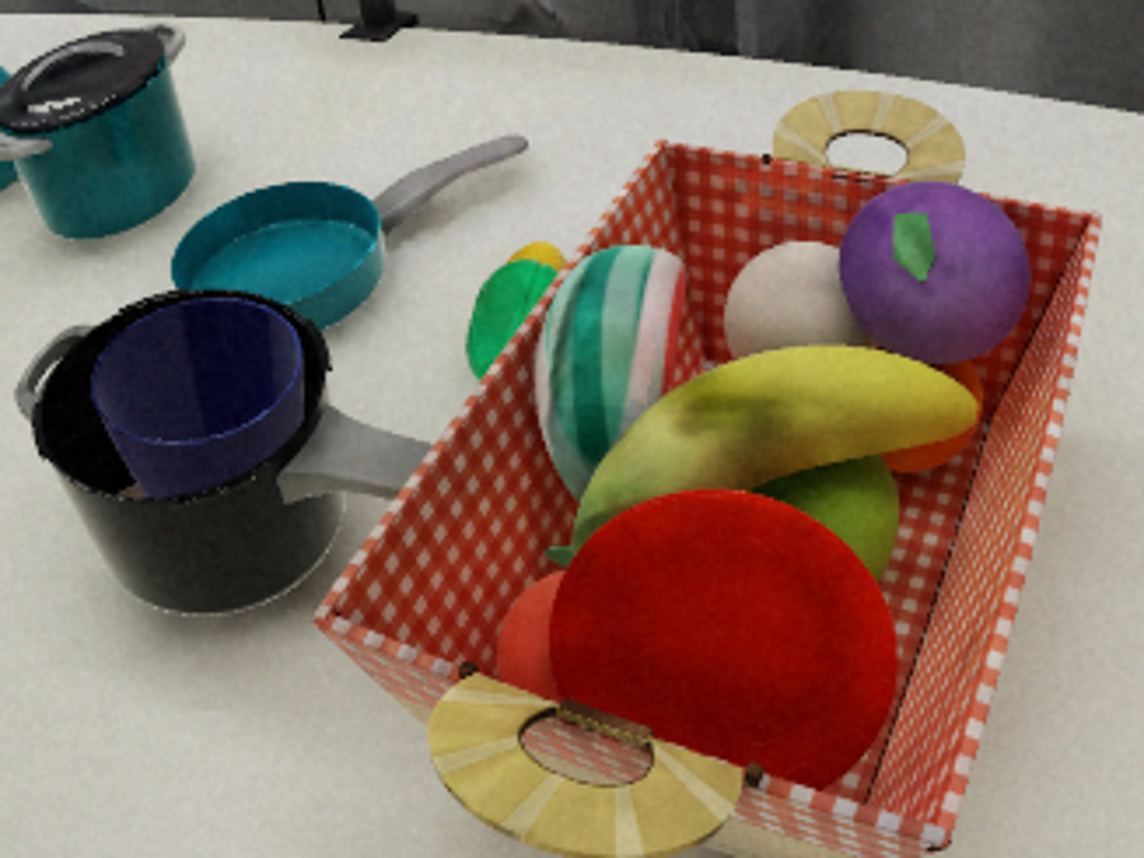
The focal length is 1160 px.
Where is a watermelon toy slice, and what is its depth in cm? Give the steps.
Position in the image: (592, 348)
Edge pixels: (535, 361), (671, 384)
Span in the image = √((671 − 535)² + (384 − 361)²) = 138 px
True span ≈ 4.7 cm
Depth = focal length × true span ÷ span in the image = 1160 × 4.7 ÷ 138 = 39.5 cm
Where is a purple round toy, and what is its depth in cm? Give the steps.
Position in the image: (946, 271)
Edge pixels: (846, 228), (1021, 315)
Span in the image = √((1021 − 846)² + (315 − 228)²) = 195 px
True span ≈ 7.1 cm
Depth = focal length × true span ÷ span in the image = 1160 × 7.1 ÷ 195 = 42.2 cm
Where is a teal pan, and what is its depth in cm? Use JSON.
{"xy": [274, 250], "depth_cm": 60.8}
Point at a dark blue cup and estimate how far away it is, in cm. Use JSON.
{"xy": [215, 407], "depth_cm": 43.9}
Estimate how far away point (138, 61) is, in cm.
61.5
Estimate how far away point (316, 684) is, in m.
0.406
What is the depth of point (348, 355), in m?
0.543
